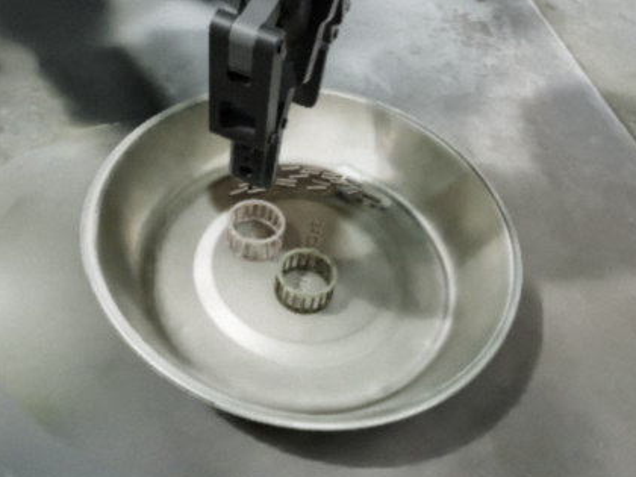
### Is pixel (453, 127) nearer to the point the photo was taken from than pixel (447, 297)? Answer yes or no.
No

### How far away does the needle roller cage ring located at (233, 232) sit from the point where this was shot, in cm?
38.7

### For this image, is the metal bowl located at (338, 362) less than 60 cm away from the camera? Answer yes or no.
Yes

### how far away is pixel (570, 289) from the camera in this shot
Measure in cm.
43.2

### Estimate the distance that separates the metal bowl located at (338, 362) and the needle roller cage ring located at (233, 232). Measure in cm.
9.3

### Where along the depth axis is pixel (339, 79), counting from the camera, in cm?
53.6

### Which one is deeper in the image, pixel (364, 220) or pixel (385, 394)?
pixel (364, 220)

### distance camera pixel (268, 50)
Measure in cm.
23.6

